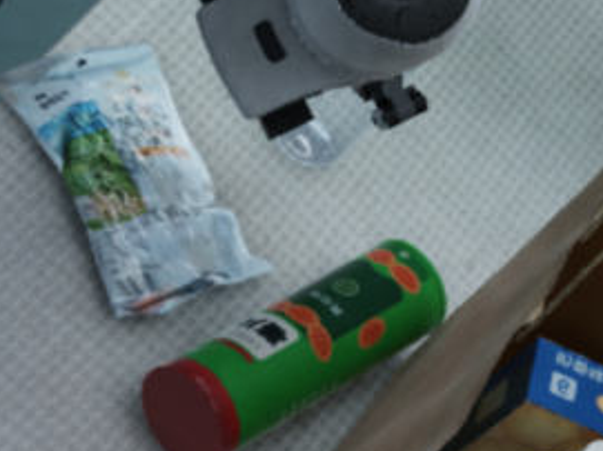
Depth of the spot at pixel (116,414) from the viewer, in cm? Number only.
Answer:
146
From this vantage point, how far off is the snack packet located at (154,185), in cm? Number only.
Answer:
153
Estimate the real-world distance between the spot at pixel (305,349) and the snack packet located at (154,185). I need it in cm. Number only.
Answer:
15
